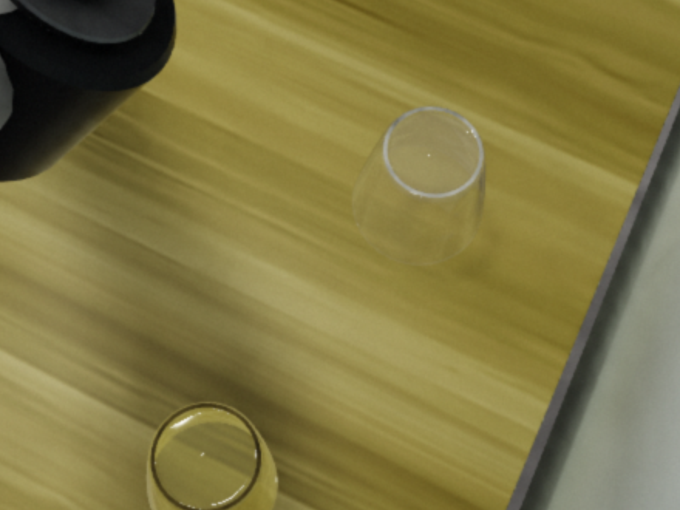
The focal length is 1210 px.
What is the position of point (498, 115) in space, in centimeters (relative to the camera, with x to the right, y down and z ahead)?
(9.8, -8.7, 75.2)

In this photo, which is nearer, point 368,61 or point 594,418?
point 594,418

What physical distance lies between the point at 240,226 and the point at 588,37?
25.5 cm

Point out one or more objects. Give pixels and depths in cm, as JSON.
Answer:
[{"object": "clear glass cup", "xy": [424, 187], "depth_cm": 65.3}, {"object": "pale yellow glass cup", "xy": [197, 452], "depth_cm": 59.5}]

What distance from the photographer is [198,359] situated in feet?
2.256

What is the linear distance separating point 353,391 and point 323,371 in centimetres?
2.0

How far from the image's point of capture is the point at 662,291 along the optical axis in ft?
2.044

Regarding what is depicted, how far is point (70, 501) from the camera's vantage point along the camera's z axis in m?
0.656

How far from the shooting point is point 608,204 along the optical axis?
2.412ft

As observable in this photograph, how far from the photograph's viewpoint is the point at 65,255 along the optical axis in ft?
2.311

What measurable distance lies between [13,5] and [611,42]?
1.715 feet

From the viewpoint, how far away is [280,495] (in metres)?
0.664

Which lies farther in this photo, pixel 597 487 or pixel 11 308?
pixel 11 308

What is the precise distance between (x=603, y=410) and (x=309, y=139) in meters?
0.239

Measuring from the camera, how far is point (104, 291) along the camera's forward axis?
0.698 m

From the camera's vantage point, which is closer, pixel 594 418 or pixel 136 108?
pixel 594 418

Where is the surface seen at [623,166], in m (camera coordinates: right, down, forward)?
(0.173, -0.054, 0.745)

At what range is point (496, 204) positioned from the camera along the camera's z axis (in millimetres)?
731
